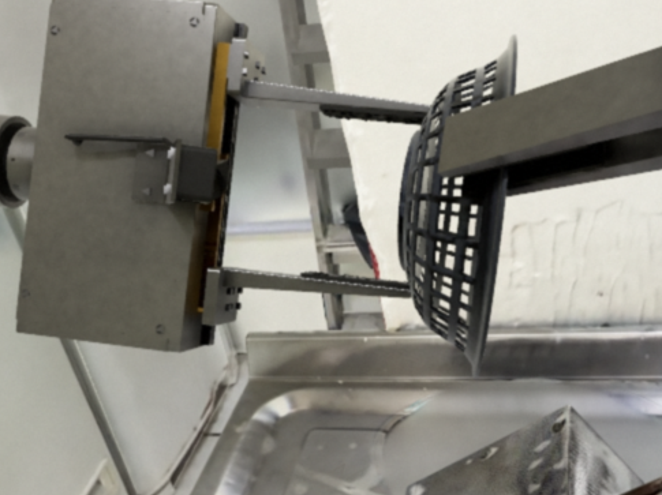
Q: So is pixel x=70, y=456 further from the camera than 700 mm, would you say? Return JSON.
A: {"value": true}
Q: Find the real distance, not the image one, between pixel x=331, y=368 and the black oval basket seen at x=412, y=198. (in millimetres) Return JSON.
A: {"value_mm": 431}
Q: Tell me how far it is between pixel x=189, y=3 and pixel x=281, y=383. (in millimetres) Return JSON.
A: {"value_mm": 408}
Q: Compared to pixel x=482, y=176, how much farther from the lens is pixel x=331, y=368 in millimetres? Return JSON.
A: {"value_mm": 432}
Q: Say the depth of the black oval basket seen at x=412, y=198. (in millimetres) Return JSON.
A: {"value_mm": 318}
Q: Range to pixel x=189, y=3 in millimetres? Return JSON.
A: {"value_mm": 403}
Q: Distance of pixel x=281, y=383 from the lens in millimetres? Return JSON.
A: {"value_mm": 737}
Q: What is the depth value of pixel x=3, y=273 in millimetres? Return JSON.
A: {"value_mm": 1396}
